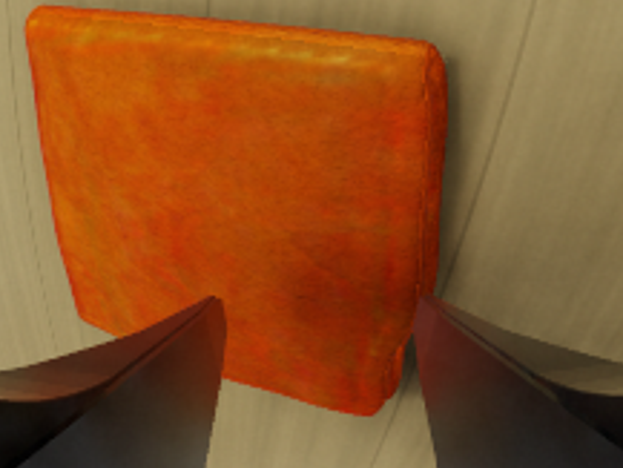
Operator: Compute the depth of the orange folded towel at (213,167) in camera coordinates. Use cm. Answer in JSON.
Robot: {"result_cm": 13.2}
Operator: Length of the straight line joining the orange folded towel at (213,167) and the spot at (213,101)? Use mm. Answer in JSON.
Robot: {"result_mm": 16}
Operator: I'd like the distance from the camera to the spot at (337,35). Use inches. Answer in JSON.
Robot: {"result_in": 4.3}
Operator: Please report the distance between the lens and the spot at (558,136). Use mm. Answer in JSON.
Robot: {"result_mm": 115}
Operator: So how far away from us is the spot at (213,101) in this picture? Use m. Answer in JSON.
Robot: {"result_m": 0.122}
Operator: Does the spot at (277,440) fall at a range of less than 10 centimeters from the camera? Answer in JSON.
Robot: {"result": false}
